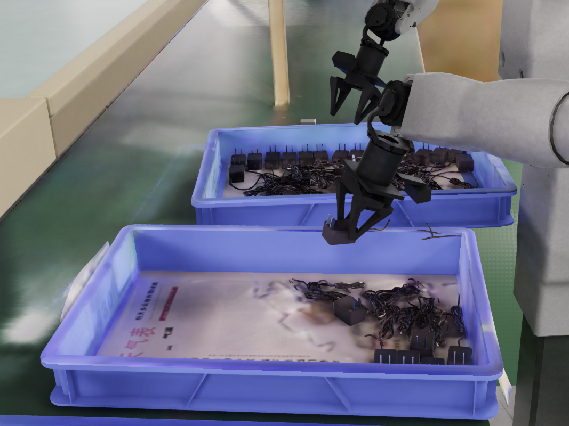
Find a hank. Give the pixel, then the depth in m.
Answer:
(392, 306), 1.356 m

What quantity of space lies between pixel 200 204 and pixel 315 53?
146.4cm

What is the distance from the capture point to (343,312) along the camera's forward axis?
1.33 meters

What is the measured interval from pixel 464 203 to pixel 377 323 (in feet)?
1.30

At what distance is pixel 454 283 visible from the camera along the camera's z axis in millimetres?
1433

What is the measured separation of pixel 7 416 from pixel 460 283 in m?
0.77

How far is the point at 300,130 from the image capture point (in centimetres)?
195.6

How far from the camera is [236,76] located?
268.9 cm

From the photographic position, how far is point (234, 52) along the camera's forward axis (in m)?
2.97

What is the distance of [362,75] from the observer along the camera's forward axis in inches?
66.18

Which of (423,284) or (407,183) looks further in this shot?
(423,284)

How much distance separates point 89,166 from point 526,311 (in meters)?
1.09

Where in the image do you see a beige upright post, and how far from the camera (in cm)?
(281,63), 233.3 cm

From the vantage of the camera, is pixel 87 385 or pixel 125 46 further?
pixel 87 385

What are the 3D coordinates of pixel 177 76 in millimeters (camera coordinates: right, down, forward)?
(-353, -449, 2719)

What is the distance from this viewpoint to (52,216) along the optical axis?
69.65 inches

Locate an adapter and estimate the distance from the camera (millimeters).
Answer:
[334, 230], 1256 millimeters

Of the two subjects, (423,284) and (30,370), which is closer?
(30,370)

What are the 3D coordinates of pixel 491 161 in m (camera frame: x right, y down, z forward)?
(0.433, -0.108, 1.715)

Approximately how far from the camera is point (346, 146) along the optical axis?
1972 mm
